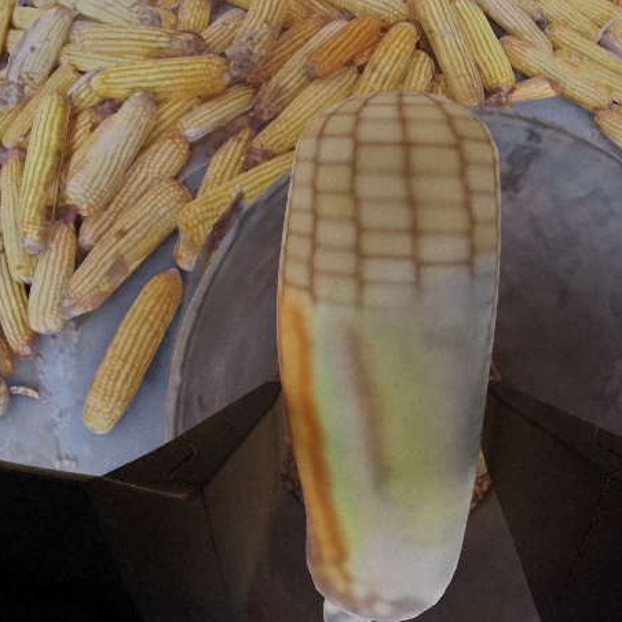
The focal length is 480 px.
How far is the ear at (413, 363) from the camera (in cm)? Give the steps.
Actual size ≈ 4.2 cm
Opposite edges: (278, 354), (489, 369)
Size in the image = √((489 - 278)² + (369 - 354)²) = 212 px
Distance = focal length · actual size / size in the image = 480 · 4.2 / 212 = 9.5 cm
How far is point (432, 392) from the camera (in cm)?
8.4
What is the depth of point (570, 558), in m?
0.063
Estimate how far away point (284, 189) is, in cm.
20.1
